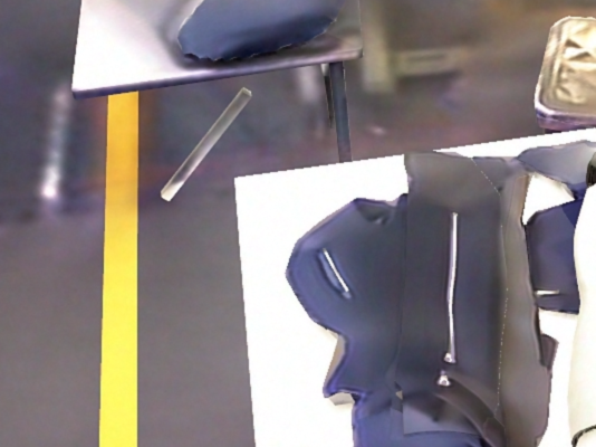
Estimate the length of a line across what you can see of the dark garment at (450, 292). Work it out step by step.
Actual size ≈ 14.0 cm
Edges: (404, 291), (506, 295)
Size in pixels = √((506 - 404)² + (295 - 291)²) = 102 px
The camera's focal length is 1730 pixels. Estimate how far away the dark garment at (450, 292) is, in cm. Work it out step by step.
Distance = focal length × actual size / size in pixels = 1730 × 14.0 / 102 = 237.5 cm
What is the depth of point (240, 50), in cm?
329.2
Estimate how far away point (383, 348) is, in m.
2.271
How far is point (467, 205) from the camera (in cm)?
249.2
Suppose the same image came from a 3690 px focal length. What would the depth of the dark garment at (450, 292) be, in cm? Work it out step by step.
Distance = focal length × actual size / size in pixels = 3690 × 14.0 / 102 = 506.5 cm
